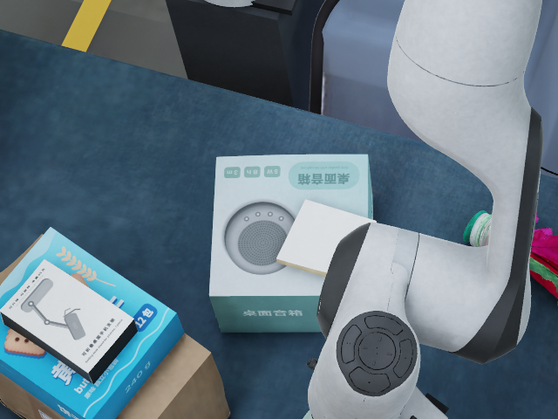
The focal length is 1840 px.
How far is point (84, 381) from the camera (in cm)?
171.0
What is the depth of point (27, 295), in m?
1.728
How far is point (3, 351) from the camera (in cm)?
173.0
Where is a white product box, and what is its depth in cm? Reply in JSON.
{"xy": [47, 322], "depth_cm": 171.3}
